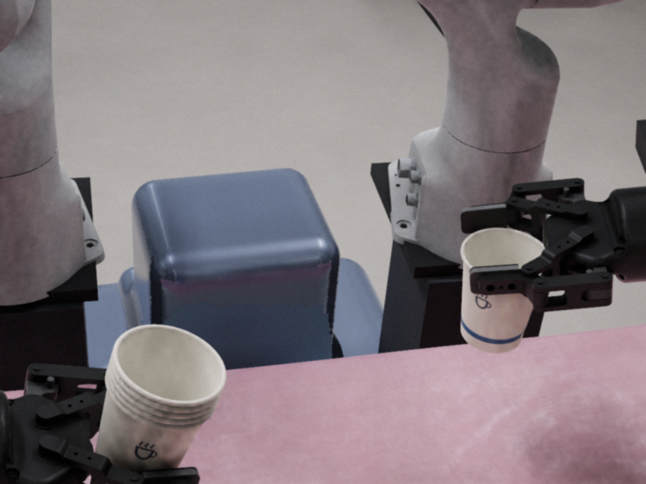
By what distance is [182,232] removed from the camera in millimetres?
1228

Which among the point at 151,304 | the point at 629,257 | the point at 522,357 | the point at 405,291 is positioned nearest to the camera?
the point at 629,257

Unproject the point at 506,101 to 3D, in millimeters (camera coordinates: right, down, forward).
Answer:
(179, -137, 1123)

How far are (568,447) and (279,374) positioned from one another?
0.901ft

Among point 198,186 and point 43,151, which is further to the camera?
point 198,186

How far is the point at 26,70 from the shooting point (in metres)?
1.038

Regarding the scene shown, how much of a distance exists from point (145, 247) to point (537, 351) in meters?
0.424

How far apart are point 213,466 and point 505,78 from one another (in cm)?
45.6

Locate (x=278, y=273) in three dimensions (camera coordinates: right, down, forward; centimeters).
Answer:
(-4.7, 3.4, 122.1)

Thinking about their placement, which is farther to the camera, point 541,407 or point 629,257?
point 541,407

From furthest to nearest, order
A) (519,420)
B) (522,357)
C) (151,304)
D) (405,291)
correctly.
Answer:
(405,291) > (151,304) > (522,357) > (519,420)

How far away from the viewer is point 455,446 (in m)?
1.033

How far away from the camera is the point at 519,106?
3.700ft

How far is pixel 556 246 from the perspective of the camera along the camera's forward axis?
34.80 inches

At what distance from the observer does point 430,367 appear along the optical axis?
1.114 meters

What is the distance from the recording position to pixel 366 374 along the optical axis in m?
1.100

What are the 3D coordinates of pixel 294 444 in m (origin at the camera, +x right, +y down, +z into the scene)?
(-0.025, 0.180, 1.021)

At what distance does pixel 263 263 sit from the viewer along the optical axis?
1.214m

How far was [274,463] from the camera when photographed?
1.001 m

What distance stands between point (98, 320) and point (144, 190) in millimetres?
404

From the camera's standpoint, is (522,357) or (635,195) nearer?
(635,195)

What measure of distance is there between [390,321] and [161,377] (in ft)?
2.148

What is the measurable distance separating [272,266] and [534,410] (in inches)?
12.44
